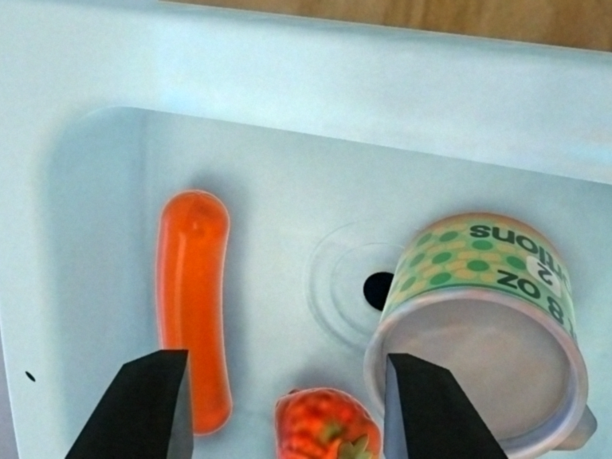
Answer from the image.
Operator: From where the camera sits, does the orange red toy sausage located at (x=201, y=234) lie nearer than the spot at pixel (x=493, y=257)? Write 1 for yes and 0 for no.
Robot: 0
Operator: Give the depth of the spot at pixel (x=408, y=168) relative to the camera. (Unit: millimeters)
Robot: around 249 millimeters
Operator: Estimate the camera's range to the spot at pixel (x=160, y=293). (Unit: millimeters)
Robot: around 270 millimeters
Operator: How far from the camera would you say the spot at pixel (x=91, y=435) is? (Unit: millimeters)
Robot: around 122 millimeters
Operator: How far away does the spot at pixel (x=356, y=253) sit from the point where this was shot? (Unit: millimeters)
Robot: around 272 millimeters
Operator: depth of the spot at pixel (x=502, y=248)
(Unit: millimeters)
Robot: around 223 millimeters
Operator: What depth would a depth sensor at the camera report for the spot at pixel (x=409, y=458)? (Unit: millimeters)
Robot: around 120 millimeters
